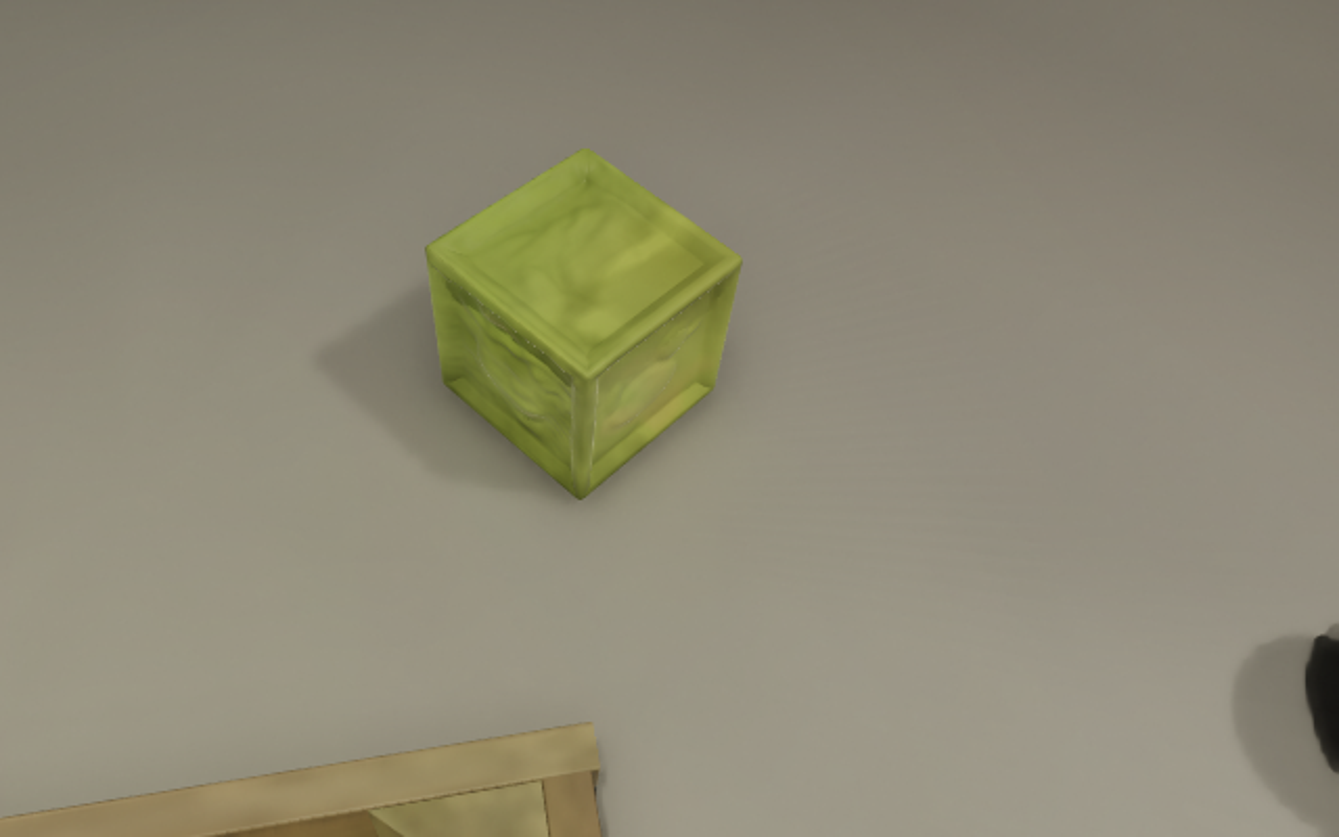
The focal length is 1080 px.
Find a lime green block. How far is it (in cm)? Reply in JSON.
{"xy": [551, 340], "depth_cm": 24.1}
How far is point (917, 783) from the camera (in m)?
0.25
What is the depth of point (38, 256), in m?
0.31
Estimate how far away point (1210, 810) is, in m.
0.25
